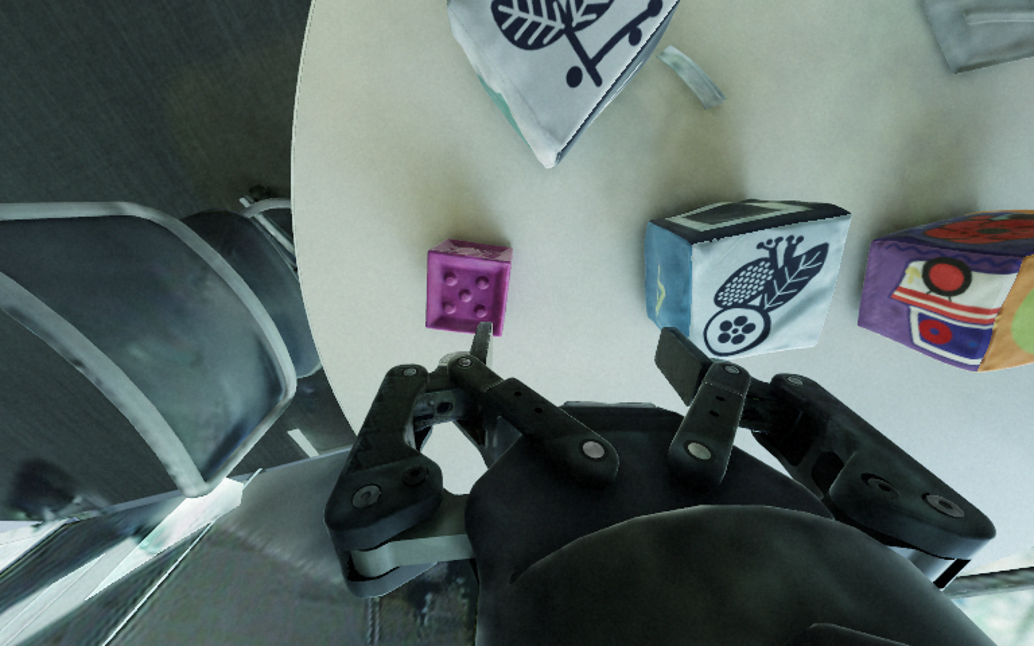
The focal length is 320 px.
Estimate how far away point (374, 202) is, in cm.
23.9
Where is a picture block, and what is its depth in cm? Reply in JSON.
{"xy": [708, 255], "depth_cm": 16.9}
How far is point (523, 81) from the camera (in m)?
0.14
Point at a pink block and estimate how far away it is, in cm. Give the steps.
Location: (462, 269)
Edges: (427, 282), (507, 292)
Size in the image = sqrt((507 - 427)^2 + (292 - 282)^2) = 81 px
Real size ≈ 5.3 cm
Distance from the camera = focal length * real size / size in the image = 320 * 5.3 / 81 = 20.9 cm
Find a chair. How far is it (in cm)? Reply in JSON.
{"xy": [186, 316], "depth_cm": 50.0}
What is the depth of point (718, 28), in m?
0.19
